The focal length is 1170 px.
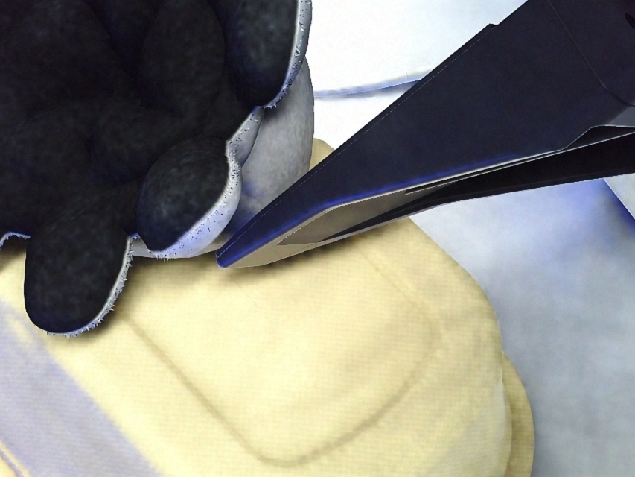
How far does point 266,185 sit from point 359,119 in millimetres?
121

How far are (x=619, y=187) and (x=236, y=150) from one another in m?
0.156

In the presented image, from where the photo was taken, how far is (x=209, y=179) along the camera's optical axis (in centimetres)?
18.9

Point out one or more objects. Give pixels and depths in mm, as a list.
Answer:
- white cable [324,92]: 333 mm

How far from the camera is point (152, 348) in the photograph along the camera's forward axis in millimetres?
230

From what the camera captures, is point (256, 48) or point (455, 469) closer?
point (256, 48)

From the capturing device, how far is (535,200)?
323 mm

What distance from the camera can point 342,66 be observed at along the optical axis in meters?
0.342

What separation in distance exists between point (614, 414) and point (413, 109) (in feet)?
0.452

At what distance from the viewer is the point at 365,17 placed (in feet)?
1.159

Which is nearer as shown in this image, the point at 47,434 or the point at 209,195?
the point at 209,195

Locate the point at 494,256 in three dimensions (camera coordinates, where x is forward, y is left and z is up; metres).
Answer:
(0.311, -0.047, -0.005)

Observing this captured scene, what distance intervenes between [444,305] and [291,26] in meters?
0.079

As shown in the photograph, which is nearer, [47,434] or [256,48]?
[256,48]

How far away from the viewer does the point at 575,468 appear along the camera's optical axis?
28.0cm

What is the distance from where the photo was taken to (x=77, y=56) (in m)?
0.217

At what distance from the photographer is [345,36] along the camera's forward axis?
348 millimetres

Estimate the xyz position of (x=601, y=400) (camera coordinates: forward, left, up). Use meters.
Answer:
(0.291, -0.070, -0.040)
